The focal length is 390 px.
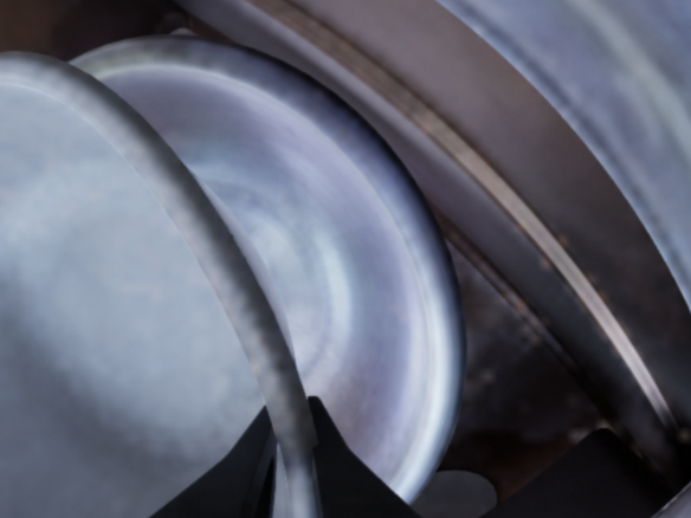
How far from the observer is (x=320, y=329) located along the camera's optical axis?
0.288m

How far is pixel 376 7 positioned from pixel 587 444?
21.0 cm

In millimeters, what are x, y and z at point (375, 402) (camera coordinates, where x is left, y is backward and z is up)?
(-21, -237, -92)

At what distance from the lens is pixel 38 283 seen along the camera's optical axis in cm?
18.0

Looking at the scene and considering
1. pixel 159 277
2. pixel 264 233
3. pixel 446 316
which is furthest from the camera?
pixel 264 233

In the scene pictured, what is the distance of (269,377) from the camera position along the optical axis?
6.9 cm

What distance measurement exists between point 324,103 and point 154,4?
0.685 feet

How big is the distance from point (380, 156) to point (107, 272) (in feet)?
0.487

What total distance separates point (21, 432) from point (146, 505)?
9.5cm

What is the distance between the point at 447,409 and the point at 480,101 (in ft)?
0.434

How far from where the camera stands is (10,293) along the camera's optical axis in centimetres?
17.2

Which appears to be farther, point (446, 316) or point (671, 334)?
point (446, 316)

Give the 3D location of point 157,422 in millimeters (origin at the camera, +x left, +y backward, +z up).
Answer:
(107, -189, -94)

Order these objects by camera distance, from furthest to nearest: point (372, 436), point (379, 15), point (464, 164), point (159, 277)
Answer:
1. point (372, 436)
2. point (159, 277)
3. point (464, 164)
4. point (379, 15)

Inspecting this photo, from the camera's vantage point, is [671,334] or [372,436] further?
[372,436]

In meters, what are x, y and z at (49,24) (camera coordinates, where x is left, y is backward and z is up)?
(0.176, -0.156, 0.151)

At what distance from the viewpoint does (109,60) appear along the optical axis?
5.50 inches

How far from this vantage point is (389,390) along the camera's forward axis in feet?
0.736

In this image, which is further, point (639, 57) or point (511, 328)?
point (511, 328)

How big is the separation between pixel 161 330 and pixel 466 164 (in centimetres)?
15.9

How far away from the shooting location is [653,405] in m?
0.120

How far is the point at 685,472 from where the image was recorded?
12.7cm

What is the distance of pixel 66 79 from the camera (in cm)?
6.2
